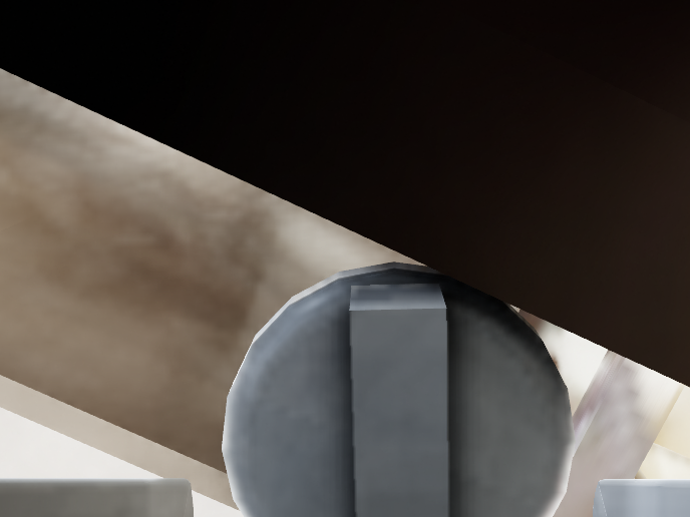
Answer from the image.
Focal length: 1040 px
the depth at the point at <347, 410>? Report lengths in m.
Around 0.097 m.
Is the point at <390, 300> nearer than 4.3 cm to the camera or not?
no
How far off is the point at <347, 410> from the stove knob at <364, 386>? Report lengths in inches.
Straight line: 0.4 in.
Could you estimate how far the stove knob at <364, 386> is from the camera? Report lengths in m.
0.087 m.
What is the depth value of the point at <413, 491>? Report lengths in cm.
Roughly 8.8 cm.
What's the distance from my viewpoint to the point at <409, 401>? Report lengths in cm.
Its depth is about 8.7 cm.
